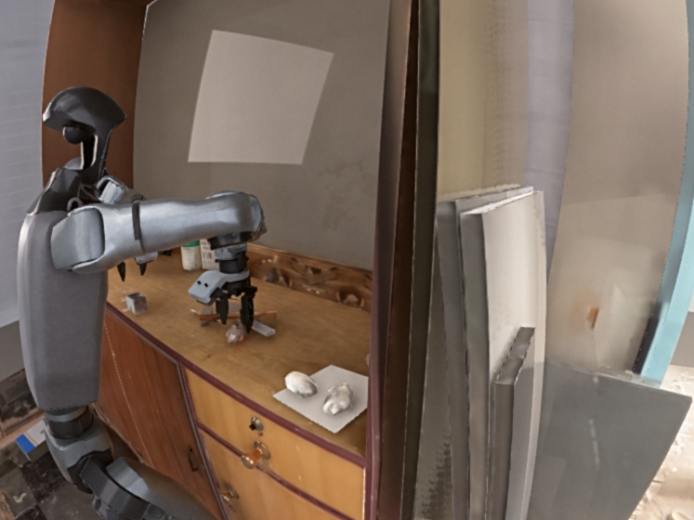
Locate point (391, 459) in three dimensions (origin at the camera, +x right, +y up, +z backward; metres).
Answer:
(0.054, -0.261, -0.444)

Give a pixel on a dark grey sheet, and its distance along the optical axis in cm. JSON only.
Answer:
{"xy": [512, 416], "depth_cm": 28.1}

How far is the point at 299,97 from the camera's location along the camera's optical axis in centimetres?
89.7

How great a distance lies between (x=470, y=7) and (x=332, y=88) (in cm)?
58.3

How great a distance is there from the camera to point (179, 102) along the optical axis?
1.218 meters

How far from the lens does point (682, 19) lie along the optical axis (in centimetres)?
43.3

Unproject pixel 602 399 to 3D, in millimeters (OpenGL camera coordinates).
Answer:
(534, -292, -625)

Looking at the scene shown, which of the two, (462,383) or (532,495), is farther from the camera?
(532,495)

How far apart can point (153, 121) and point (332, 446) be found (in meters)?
1.441

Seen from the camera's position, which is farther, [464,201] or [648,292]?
[648,292]

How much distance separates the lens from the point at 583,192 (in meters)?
0.654

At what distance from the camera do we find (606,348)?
0.681 metres

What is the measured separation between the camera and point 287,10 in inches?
34.36

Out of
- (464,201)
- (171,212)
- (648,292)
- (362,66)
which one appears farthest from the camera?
(362,66)

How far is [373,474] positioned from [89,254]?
43.7 cm

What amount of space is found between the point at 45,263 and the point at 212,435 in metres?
0.457

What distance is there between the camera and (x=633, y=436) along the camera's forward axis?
0.591 m

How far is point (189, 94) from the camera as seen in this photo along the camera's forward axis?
3.861 feet
